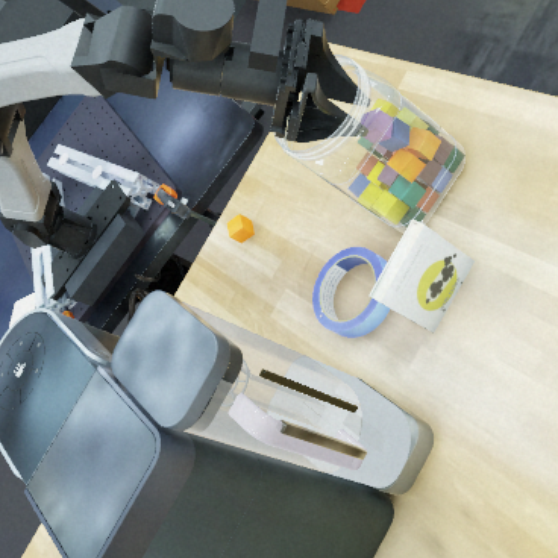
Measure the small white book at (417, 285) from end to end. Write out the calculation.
Physical size ≈ 8.9 cm
Endpoints: (400, 315), (444, 239)
Size in pixels = √((444 - 400)² + (315 - 239)²) = 88 px
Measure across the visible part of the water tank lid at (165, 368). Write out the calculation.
Physical size ≈ 8.2 cm
Endpoints: (139, 402), (204, 321)
Size in pixels = √((204 - 139)² + (402 - 321)²) = 104 px
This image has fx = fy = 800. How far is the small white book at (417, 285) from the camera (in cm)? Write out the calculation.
Distance from the camera = focal length · physical size / size in pixels = 800 · 8.9 / 88 = 80.9 cm
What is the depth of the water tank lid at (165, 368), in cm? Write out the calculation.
Distance from the camera = focal length · physical size / size in pixels = 800 · 8.2 / 104 = 63.1 cm
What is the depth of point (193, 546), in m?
0.622
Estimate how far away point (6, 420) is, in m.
0.722
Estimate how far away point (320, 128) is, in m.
0.833
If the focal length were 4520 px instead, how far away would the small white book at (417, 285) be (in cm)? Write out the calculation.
Distance from the camera = focal length · physical size / size in pixels = 4520 · 8.9 / 88 = 457.1 cm
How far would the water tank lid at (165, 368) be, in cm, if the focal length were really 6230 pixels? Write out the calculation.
Distance from the camera = focal length · physical size / size in pixels = 6230 · 8.2 / 104 = 491.2 cm
